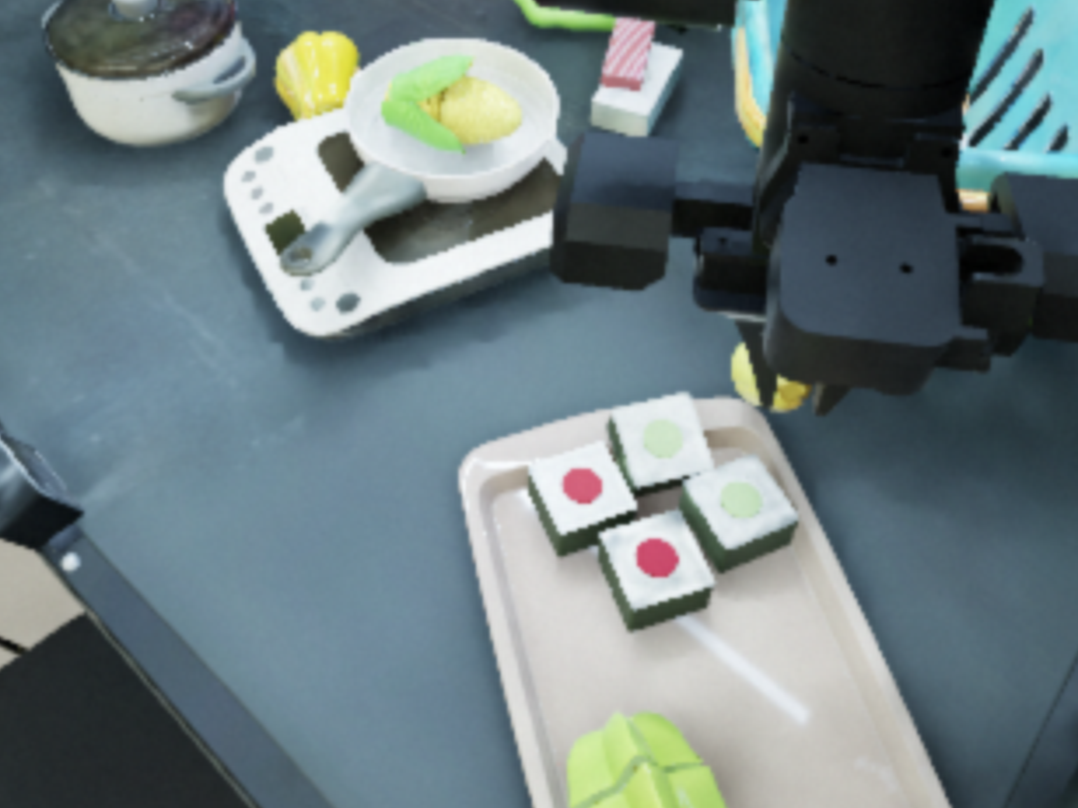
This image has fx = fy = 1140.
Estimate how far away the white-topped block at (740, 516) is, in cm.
48.2
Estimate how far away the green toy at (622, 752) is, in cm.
42.2
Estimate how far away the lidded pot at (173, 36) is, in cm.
67.4
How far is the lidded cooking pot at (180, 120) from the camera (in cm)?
69.7
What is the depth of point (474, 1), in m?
0.806
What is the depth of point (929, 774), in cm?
42.9
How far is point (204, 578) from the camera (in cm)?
50.0
